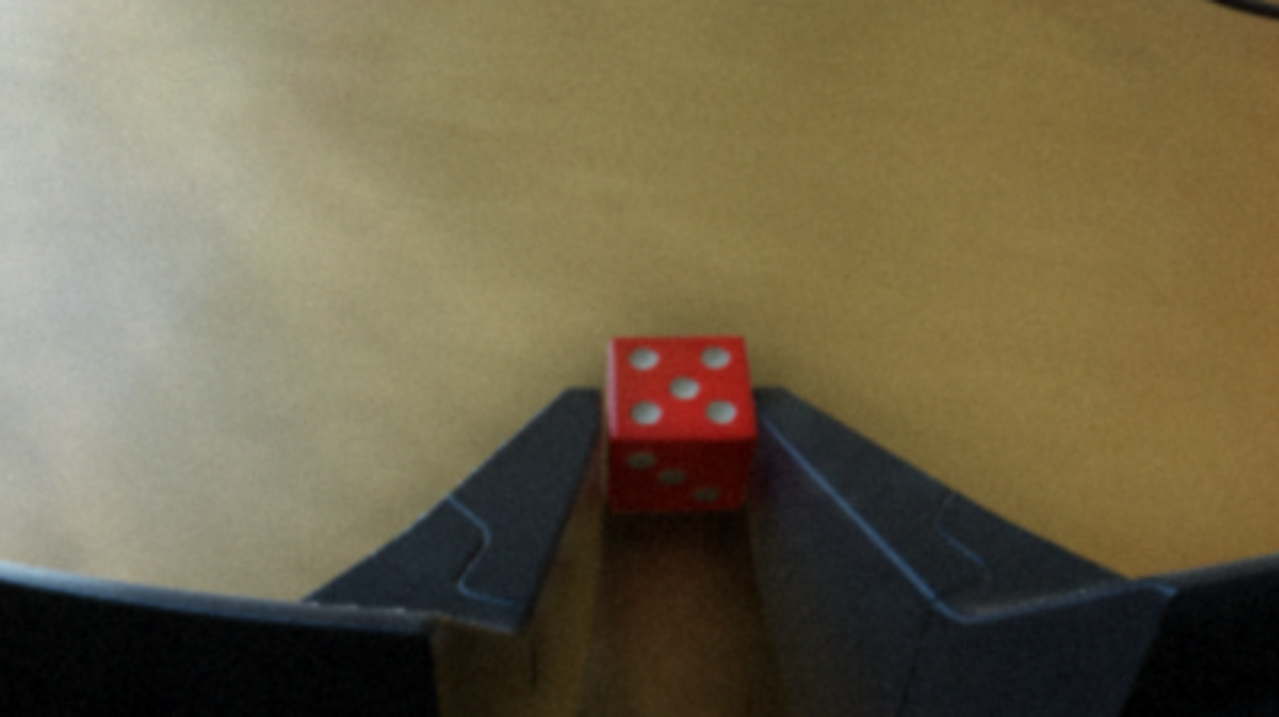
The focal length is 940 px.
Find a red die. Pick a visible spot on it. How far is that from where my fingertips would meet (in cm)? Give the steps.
Where the fingertips would meet: at (665, 429), depth ≈ 10.9 cm
Red die: at (693, 447), depth ≈ 9.4 cm
Ahead = object depth - fingertip depth = 9.4 - 10.9 = -1.5 cm
Right of the fingertips ≈ 0.2 cm
Down from the fingertips ≈ -0.1 cm
Total distance = sqrt(ahead^2 + right^2 + down^2) = sqrt((-1.5)^2 + 0.2^2 + (-0.1)^2) = 1.5 cm
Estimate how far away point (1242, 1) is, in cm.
15.1
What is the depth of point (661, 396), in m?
0.098
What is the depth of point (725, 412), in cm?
9.6
